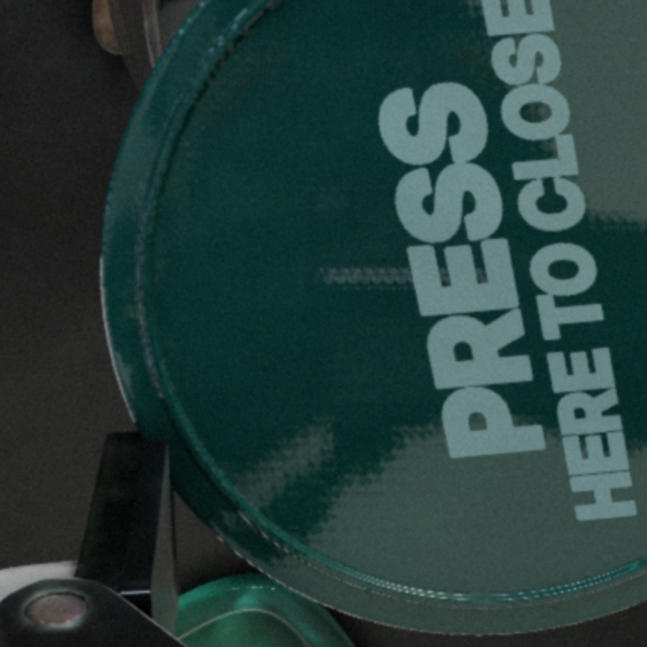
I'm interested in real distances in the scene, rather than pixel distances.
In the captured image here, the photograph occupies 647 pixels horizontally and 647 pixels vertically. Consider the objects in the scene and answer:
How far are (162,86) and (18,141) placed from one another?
15.2cm

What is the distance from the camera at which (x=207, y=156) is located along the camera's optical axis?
144 mm

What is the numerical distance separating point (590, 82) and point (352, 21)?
2.6cm

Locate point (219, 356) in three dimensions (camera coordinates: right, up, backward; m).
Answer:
(-0.011, -0.003, -0.151)

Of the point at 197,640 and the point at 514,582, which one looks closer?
the point at 514,582

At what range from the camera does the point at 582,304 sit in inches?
5.97

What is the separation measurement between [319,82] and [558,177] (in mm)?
27

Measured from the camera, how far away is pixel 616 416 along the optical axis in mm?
156

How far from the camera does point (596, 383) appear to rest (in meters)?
0.155

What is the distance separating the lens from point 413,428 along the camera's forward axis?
0.508 feet

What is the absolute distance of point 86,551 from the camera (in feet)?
0.427

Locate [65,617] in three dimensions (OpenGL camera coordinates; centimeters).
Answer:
(-2.1, -2.4, -11.3)

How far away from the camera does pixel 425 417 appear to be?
15.5 centimetres

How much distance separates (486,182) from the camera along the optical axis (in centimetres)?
14.7

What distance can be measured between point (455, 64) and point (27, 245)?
0.550 ft

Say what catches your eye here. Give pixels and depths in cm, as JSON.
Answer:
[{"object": "green lid", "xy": [464, 260], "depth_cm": 14.9}]

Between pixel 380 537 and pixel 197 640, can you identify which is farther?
pixel 197 640
